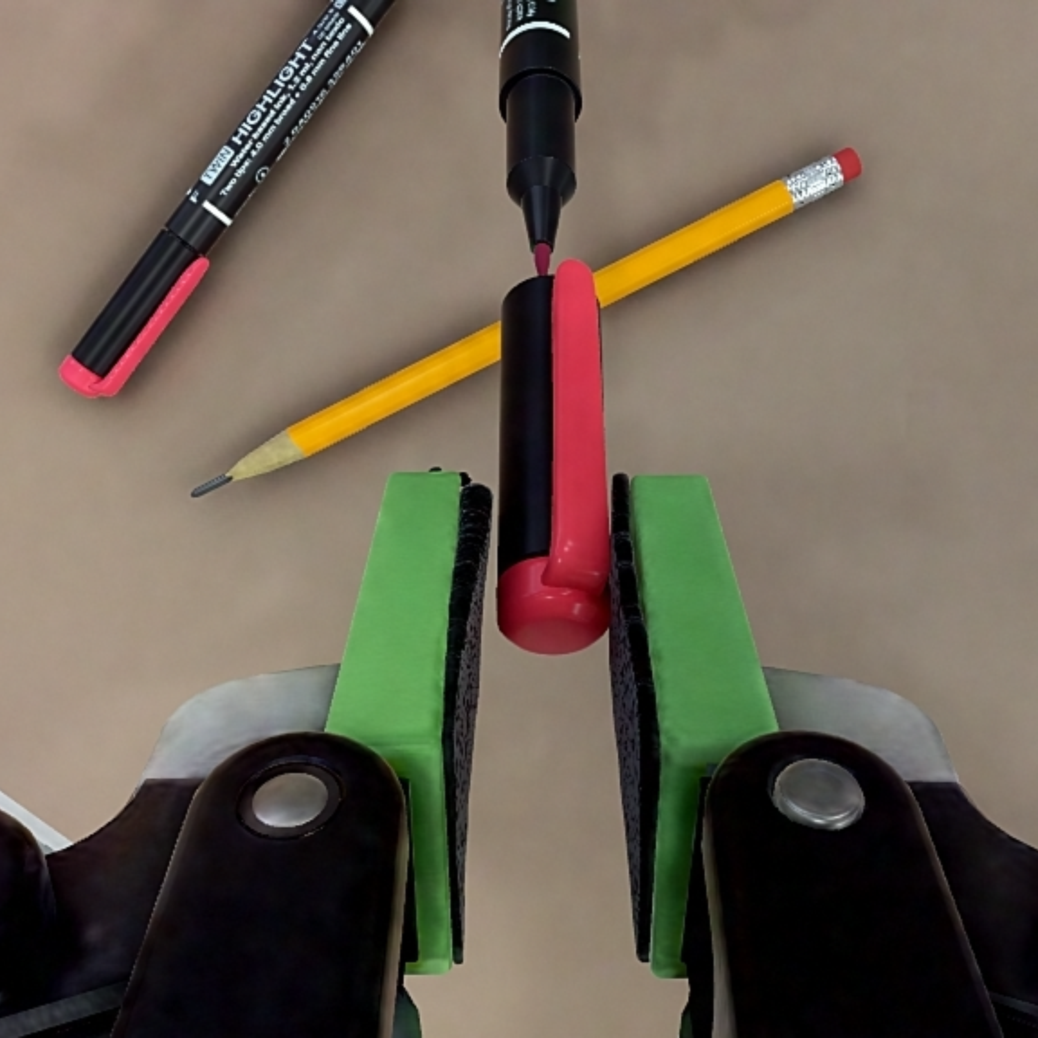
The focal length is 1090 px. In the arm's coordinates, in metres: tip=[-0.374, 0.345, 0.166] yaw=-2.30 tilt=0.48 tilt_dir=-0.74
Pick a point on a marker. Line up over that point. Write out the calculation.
Marker: pixel (534, 109)
Going straight down, the gripper lands at: (538, 518)
Error right in the image ≈ -0.002 m
Error up in the image ≈ 0.053 m
Image right, in the arm's axes = (cos(yaw), sin(yaw)) = (cos(-2.30), sin(-2.30)) = (-0.666, -0.746)
Image up, in the arm's axes = (-sin(yaw), cos(yaw)) = (0.746, -0.666)
Move = error right * image right + error up * image up = -0.002 * (-0.666, -0.746) + 0.053 * (0.746, -0.666) = (0.041, -0.034) m
Goal = tip + move = (-0.374, 0.345) + (0.041, -0.034) = (-0.333, 0.311) m
Distance to move = sqrt(0.041^2 + (-0.034)^2) = 0.053 m
Lined up already (within 0.02 m)? 0.053 >= 0.02, so no
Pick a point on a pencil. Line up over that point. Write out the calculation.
Pencil: pixel (363, 406)
Going straight down, the gripper lands at: (538, 518)
Error right in the image ≈ -0.038 m
Error up in the image ≈ 0.025 m
Image right, in the arm's axes = (cos(yaw), sin(yaw)) = (cos(-2.30), sin(-2.30)) = (-0.666, -0.746)
Image up, in the arm's axes = (-sin(yaw), cos(yaw)) = (0.746, -0.666)
Move = error right * image right + error up * image up = -0.038 * (-0.666, -0.746) + 0.025 * (0.746, -0.666) = (0.044, 0.012) m
Goal = tip + move = (-0.374, 0.345) + (0.044, 0.012) = (-0.330, 0.357) m
Distance to move = sqrt(0.044^2 + 0.012^2) = 0.046 m
Lined up already (within 0.02 m)? 0.046 >= 0.02, so no
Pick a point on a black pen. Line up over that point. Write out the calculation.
Black pen: pixel (337, 26)
Going straight down, the gripper lands at: (538, 518)
Error right in the image ≈ -0.042 m
Error up in the image ≈ 0.104 m
Image right, in the arm's axes = (cos(yaw), sin(yaw)) = (cos(-2.30), sin(-2.30)) = (-0.666, -0.746)
Image up, in the arm's axes = (-sin(yaw), cos(yaw)) = (0.746, -0.666)
Move = error right * image right + error up * image up = -0.042 * (-0.666, -0.746) + 0.104 * (0.746, -0.666) = (0.106, -0.038) m
Goal = tip + move = (-0.374, 0.345) + (0.106, -0.038) = (-0.268, 0.307) m
Distance to move = sqrt(0.106^2 + (-0.038)^2) = 0.113 m
Lined up already (within 0.02 m)? 0.113 >= 0.02, so no
